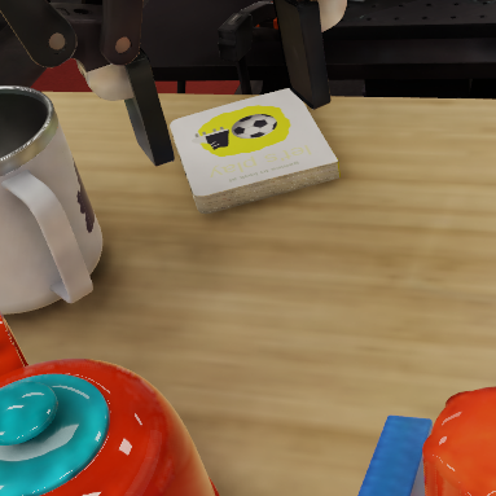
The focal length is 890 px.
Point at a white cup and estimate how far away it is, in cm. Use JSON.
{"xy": [22, 223], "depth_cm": 44.8}
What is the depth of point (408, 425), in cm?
28.2
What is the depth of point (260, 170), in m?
0.54
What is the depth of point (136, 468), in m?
0.30
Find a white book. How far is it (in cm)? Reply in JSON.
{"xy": [227, 172], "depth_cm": 54.3}
